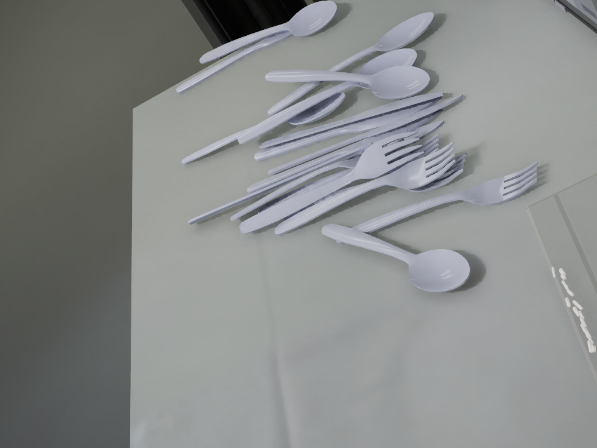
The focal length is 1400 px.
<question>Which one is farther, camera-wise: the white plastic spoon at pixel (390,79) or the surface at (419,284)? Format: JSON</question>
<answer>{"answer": "white plastic spoon at pixel (390,79)"}</answer>
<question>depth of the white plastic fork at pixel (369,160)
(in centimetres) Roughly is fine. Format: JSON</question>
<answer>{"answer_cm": 95}</answer>
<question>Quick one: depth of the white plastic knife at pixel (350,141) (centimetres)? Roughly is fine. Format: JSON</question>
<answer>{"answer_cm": 101}</answer>
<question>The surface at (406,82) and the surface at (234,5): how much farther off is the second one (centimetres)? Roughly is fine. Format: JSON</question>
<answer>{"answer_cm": 45}</answer>
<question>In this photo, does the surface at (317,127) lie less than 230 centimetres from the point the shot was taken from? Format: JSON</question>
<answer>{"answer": true}</answer>
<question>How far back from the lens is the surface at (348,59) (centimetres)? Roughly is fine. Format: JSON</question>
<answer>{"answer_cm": 109}</answer>
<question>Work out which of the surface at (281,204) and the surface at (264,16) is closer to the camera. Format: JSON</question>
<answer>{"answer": "surface at (281,204)"}</answer>
